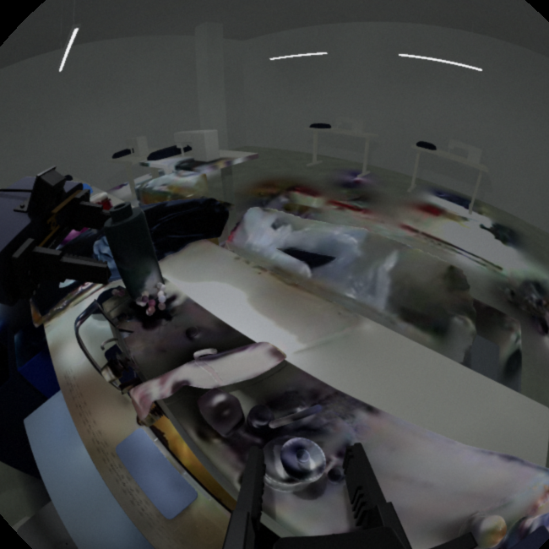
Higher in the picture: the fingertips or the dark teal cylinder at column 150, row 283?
the dark teal cylinder at column 150, row 283
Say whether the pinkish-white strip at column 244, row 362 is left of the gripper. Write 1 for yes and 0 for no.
1
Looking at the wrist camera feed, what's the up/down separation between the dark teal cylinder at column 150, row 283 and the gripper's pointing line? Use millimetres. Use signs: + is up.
63
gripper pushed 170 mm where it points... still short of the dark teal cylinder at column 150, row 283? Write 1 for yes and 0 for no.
0
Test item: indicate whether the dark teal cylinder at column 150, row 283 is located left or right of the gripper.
left
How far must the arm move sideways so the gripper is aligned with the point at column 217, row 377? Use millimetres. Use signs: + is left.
53
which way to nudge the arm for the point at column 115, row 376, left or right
left
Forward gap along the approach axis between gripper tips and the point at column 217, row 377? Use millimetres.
53
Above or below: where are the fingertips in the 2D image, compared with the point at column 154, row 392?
below
